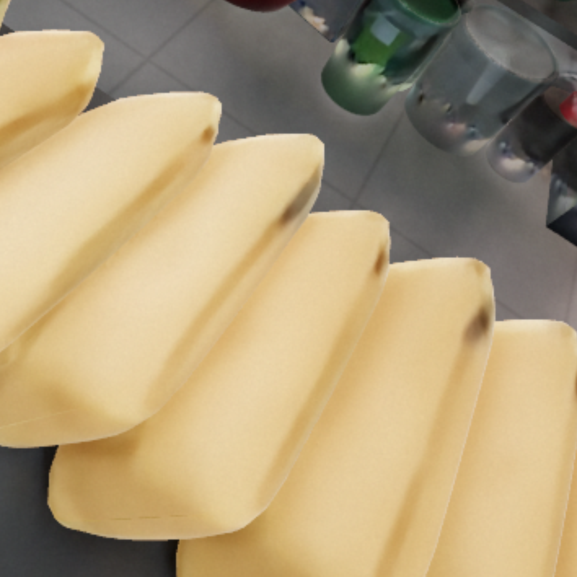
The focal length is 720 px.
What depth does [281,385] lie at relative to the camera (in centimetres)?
16.4

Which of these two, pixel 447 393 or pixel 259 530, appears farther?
pixel 447 393

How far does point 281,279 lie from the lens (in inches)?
7.29

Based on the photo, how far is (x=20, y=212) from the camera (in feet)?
0.51

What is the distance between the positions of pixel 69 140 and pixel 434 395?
11.0 cm

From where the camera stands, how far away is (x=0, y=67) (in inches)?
6.80

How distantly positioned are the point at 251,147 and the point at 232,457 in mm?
94

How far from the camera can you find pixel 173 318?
0.16 metres

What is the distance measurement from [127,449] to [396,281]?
0.310ft

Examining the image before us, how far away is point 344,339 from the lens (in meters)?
0.18

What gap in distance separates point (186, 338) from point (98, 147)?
0.180 ft

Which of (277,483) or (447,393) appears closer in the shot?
(277,483)

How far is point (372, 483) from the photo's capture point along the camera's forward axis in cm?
16.2

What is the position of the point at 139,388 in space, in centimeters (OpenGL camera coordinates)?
(-3.1, -2.1, -14.7)

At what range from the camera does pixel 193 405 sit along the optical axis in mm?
155

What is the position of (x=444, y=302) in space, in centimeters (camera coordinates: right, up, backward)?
(4.2, -0.4, -20.4)
